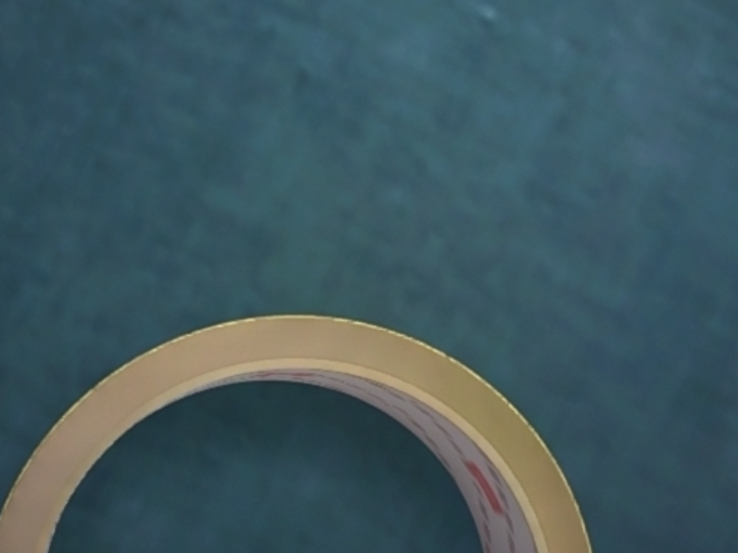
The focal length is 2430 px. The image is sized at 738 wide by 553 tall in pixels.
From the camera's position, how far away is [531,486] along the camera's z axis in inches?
14.22

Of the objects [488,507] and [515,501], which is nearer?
[515,501]

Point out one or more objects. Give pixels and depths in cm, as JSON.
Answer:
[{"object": "yellow tape", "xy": [522, 498], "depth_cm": 36.1}]

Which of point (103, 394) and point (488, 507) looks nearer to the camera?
point (103, 394)

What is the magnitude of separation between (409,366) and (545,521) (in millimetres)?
31

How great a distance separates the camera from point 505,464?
361 millimetres

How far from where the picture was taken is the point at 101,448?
35.6 cm

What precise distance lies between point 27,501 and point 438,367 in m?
0.064

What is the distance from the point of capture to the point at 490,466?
36.5 cm

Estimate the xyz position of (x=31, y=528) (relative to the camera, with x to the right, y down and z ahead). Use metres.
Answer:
(-0.049, 0.037, 0.354)

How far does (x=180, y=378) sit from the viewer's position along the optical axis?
14.09 inches

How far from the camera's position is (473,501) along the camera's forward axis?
0.404 meters

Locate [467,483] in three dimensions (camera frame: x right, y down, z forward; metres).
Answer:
(0.016, 0.034, 0.400)

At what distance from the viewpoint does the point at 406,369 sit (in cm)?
36.1

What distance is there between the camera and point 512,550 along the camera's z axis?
15.06 inches
